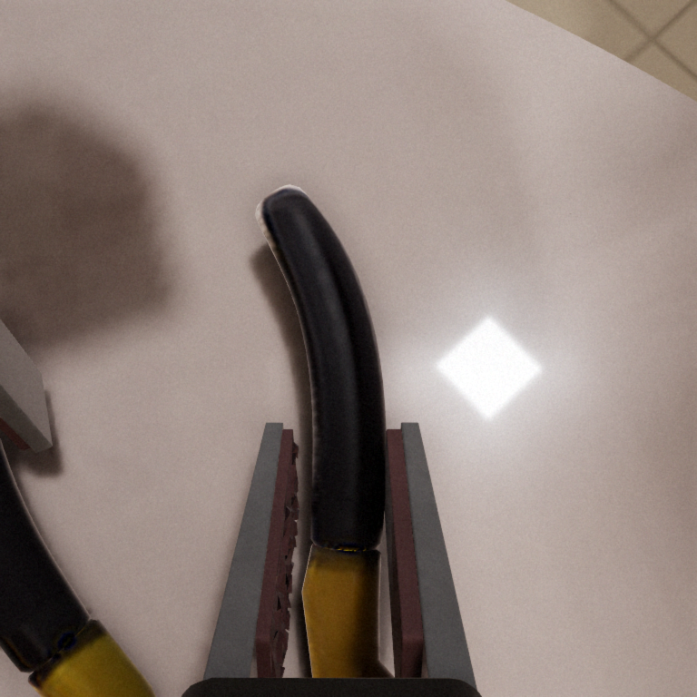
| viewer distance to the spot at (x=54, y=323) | 19.3 cm. |
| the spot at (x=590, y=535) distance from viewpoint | 18.2 cm. |
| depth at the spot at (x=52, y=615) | 15.5 cm. |
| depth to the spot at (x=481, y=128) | 20.3 cm. |
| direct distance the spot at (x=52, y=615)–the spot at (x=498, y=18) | 17.5 cm. |
